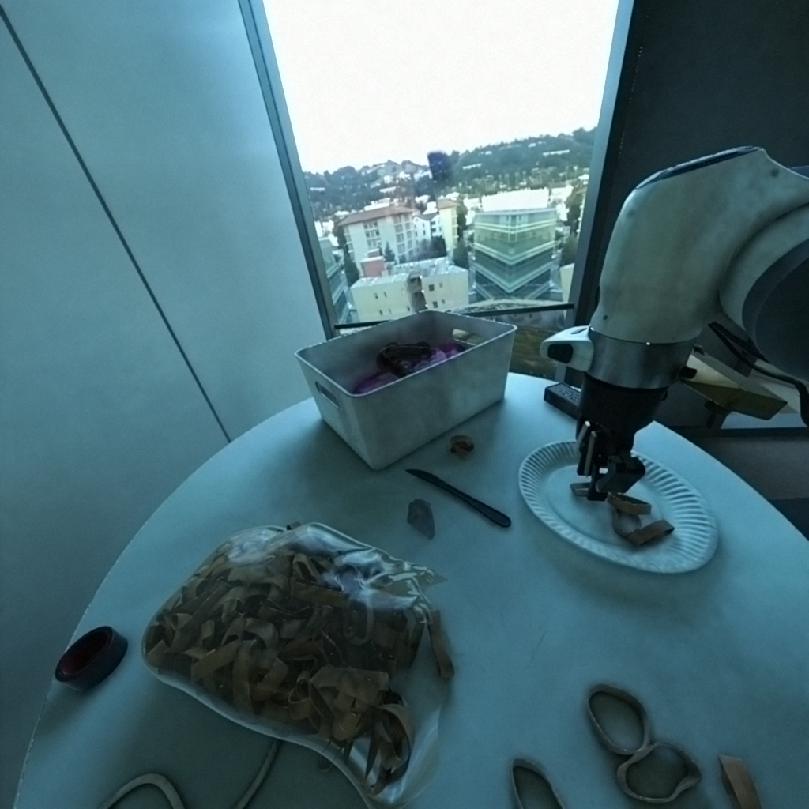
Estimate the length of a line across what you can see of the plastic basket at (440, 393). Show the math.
Physical span ≈ 43.4 cm
Edge pixels: (321, 417), (516, 330)
Apparent span = √((516 - 321)² + (417 - 330)²) = 214 px
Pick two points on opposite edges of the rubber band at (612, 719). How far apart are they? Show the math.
Physical span ≈ 4.4 cm
Edge pixels: (594, 729), (642, 705)
Apparent span = √((642 - 594)² + (729 - 705)²) = 54 px
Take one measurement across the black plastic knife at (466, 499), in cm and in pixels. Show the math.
Physical span ≈ 17.4 cm
Edge pixels: (414, 469), (511, 525)
Apparent span = √((511 - 414)² + (525 - 469)²) = 112 px
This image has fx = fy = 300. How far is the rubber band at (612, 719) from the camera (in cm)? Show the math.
Distance = focal length × physical span / apparent span = 300 × 4.4 / 54 = 24.4 cm
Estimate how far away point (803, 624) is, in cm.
27.7
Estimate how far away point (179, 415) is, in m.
0.817
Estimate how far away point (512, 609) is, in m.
0.316
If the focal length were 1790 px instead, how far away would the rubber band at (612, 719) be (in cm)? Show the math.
Distance = focal length × physical span / apparent span = 1790 × 4.4 / 54 = 145.9 cm
